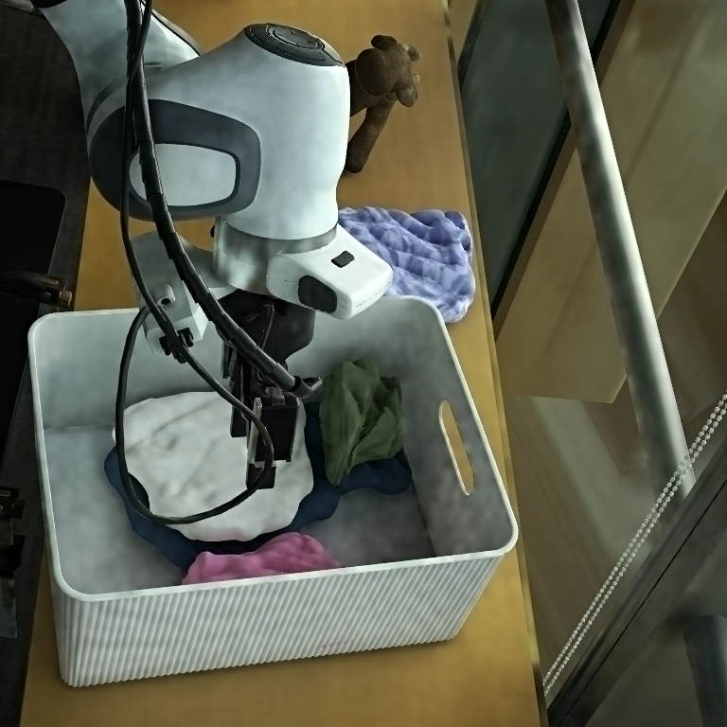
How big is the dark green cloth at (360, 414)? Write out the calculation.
True size ≈ 9.6 cm
Endpoints: (355, 360), (366, 460)
Apparent size = √((366 − 355)² + (460 − 360)²) = 101 px
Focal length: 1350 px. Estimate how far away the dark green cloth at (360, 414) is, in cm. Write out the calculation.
Depth = focal length × true size / apparent size = 1350 × 9.6 / 101 = 128.3 cm
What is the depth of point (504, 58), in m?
1.889
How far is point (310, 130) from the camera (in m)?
0.901
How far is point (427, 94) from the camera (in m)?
1.756
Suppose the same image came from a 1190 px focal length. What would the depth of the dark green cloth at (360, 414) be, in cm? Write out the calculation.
Depth = focal length × true size / apparent size = 1190 × 9.6 / 101 = 113.1 cm
